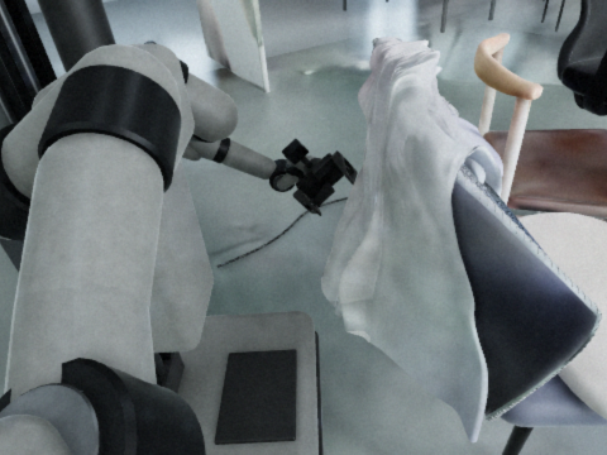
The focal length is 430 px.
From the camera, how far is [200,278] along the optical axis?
69.0 cm

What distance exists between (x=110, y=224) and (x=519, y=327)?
374 millimetres

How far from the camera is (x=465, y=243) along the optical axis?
399 millimetres

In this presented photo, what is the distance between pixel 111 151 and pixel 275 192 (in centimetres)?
159.6

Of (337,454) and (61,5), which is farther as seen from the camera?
(337,454)

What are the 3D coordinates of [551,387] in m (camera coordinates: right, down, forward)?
(0.325, 0.209, 0.563)

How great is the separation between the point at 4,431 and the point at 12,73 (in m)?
0.429

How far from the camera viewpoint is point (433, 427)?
0.990 metres

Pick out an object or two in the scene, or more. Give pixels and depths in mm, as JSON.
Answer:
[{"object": "white garment", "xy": [397, 303], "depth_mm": 529}]

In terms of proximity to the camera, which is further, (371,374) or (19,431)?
(371,374)

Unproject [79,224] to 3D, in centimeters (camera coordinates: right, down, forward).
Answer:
(-12.3, -0.2, 23.9)

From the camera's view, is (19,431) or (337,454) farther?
(337,454)

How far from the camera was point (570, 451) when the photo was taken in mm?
923

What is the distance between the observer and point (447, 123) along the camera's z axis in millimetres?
407

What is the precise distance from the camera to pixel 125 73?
30.4cm

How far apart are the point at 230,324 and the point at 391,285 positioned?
23.45 inches

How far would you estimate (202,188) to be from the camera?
1.939 metres

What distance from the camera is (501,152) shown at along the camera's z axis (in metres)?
1.100
